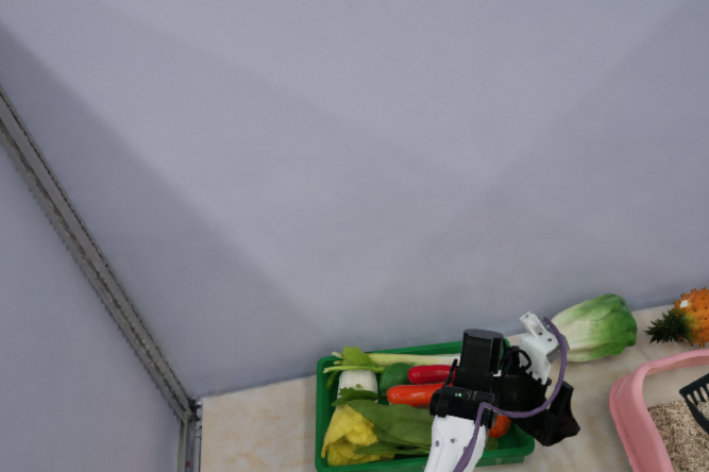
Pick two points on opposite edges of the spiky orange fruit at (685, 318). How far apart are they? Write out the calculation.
True span ≈ 9.5 cm
Edge pixels: (672, 303), (707, 343)
Apparent span = sqrt((707 - 672)^2 + (343 - 303)^2) = 53 px
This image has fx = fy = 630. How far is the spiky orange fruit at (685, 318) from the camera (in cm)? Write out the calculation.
Distance = focal length * true span / apparent span = 630 * 9.5 / 53 = 112.9 cm
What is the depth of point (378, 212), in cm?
105.3
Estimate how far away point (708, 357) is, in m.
1.044
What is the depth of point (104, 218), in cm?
98.5
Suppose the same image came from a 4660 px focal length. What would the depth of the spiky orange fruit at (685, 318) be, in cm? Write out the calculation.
Distance = focal length * true span / apparent span = 4660 * 9.5 / 53 = 835.3 cm
